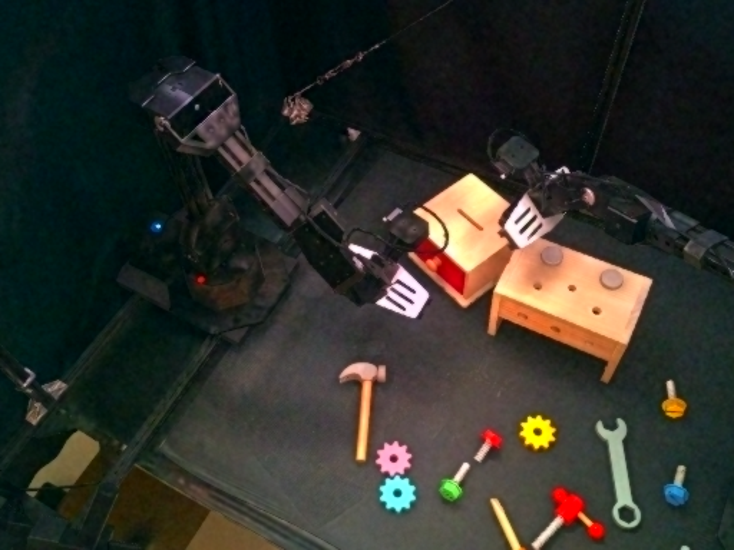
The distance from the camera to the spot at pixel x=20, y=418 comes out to 116.1 centimetres.
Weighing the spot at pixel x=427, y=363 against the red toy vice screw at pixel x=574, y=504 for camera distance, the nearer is the red toy vice screw at pixel x=574, y=504.
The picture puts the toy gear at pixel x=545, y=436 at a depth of 110.3 centimetres.
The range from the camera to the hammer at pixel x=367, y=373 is 115.7 centimetres.
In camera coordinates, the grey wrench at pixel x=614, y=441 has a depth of 109.3 centimetres.
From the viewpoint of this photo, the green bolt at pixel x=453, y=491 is 104.2 centimetres away.
